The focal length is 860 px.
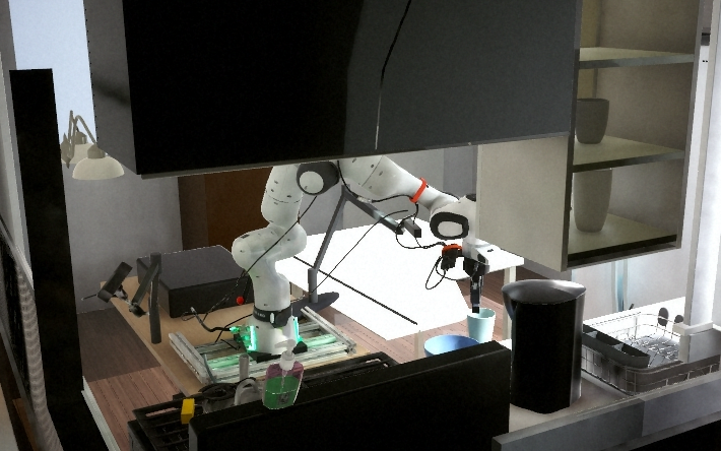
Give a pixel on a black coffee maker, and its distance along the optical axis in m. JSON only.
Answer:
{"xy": [540, 343], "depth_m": 2.203}

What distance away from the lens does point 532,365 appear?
7.319 feet

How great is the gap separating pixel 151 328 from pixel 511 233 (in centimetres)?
136.2

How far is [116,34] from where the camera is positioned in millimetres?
1398

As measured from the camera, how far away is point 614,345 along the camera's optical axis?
2.298 metres

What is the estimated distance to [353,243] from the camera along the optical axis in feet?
13.419

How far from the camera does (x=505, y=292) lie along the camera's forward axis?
227.8 cm

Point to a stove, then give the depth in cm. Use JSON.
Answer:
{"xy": [146, 421], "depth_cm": 216.8}

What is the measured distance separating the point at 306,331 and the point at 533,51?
58.21 inches

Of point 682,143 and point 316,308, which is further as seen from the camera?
point 316,308

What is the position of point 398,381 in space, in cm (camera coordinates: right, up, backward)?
(8.2, -33.5, -183.9)

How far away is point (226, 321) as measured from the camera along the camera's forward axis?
119.83 inches

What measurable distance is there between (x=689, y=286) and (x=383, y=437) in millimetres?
864

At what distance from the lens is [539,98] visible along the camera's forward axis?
175.3 centimetres

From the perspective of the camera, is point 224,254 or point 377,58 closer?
point 377,58

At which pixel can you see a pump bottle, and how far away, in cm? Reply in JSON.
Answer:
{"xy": [275, 383], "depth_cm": 165.9}

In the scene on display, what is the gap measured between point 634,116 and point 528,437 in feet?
2.708

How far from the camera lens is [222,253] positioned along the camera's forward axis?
3453 millimetres

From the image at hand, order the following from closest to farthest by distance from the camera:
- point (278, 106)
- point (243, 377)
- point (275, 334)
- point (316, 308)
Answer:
point (278, 106) < point (243, 377) < point (275, 334) < point (316, 308)

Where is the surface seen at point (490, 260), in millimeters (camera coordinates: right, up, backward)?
(365, -98, -2390)
